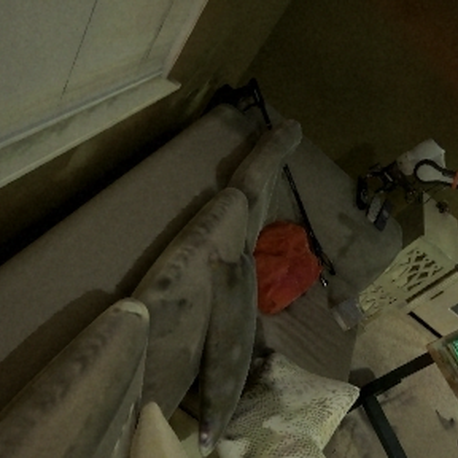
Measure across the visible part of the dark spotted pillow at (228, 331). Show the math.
Physical size ~ 43.9 cm
Opposite edges: (219, 440), (234, 262)
Apparent size = sqrt((234 - 219)**2 + (440 - 262)**2) = 179 px
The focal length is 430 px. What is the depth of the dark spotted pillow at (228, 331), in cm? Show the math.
Distance = focal length * physical size / apparent size = 430 * 43.9 / 179 = 105.5 cm
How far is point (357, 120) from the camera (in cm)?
228.4
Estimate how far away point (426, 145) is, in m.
1.72
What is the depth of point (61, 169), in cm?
104.1
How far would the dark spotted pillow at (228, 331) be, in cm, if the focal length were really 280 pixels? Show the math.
Distance = focal length * physical size / apparent size = 280 * 43.9 / 179 = 68.7 cm
